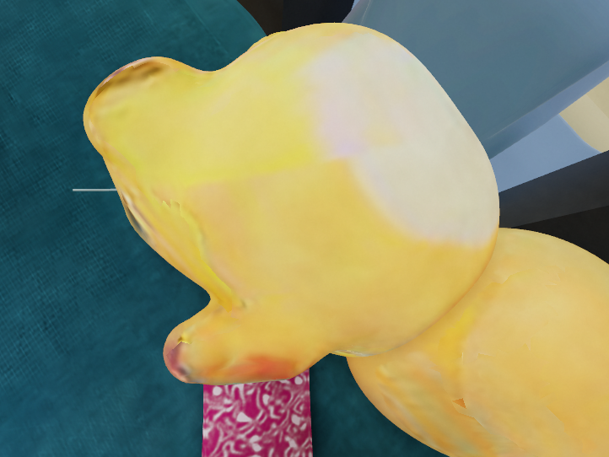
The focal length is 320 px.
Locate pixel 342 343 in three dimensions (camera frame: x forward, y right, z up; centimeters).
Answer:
(10.4, 1.1, -3.7)

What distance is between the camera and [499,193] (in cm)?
50.5

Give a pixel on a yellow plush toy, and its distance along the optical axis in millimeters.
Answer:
(310, 209), 82 millimeters

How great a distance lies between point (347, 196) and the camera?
82 millimetres

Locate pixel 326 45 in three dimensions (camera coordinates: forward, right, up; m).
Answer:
(0.085, 0.004, 0.047)

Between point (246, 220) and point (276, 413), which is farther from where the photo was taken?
point (276, 413)

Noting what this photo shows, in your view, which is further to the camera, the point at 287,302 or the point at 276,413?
the point at 276,413

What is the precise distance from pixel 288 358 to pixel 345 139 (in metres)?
0.07

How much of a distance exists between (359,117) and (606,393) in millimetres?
94

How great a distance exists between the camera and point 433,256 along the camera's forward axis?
0.299ft

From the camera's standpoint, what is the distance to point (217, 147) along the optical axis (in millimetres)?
80

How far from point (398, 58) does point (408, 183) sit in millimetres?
36

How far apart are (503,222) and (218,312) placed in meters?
0.35

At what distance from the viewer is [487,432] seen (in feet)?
0.33

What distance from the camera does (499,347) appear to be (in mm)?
96

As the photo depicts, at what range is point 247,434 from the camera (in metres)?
0.16

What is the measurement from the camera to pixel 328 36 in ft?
0.29
